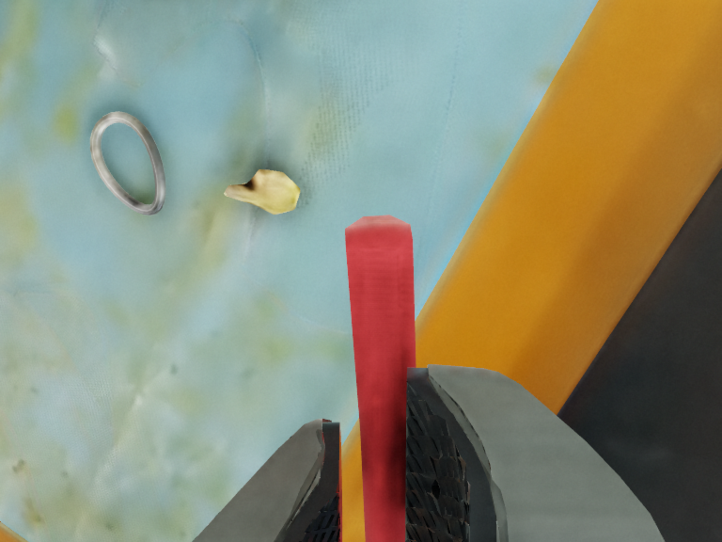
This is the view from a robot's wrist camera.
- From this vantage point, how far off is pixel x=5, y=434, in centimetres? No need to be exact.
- 27 cm
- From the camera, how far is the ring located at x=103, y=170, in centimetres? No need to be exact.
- 24 cm
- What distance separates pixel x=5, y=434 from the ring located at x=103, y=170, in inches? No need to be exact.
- 4 in
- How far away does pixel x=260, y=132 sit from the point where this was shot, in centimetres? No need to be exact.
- 23 cm
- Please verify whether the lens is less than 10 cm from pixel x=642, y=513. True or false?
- true
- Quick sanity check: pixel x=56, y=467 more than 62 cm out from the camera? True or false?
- false
